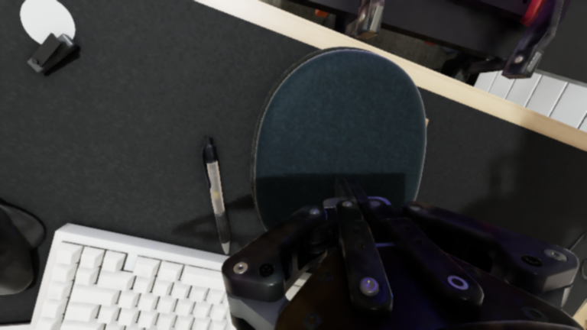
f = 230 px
fingertips to the pen seen at <223, 218>	15 centimeters
fingertips to the nail clipper seen at <44, 58>	26 centimeters
fingertips to the spot at pixel <326, 68>	9 centimeters
